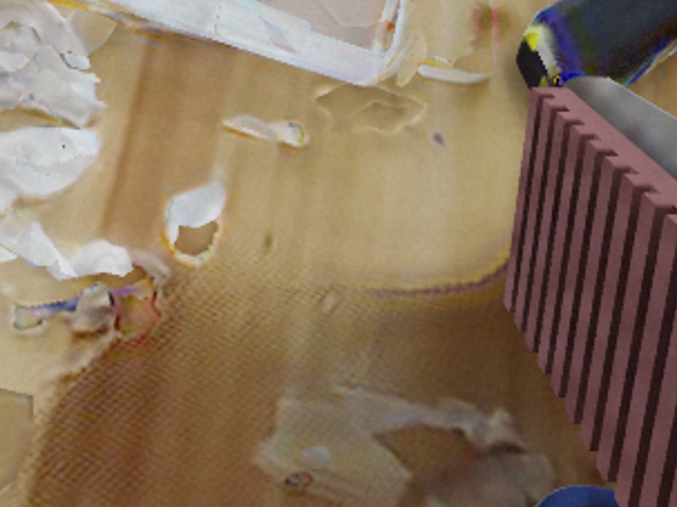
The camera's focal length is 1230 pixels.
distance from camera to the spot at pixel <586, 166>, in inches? Approx. 3.5 inches.
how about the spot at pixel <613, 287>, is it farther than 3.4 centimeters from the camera Yes.
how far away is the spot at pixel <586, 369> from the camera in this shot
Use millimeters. Approx. 88 millimeters.
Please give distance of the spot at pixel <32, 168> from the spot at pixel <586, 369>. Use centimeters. Approx. 20.7 centimeters.
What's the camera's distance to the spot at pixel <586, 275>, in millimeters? Approx. 88 millimeters.
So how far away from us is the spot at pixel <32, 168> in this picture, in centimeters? Approx. 27.4 centimeters.
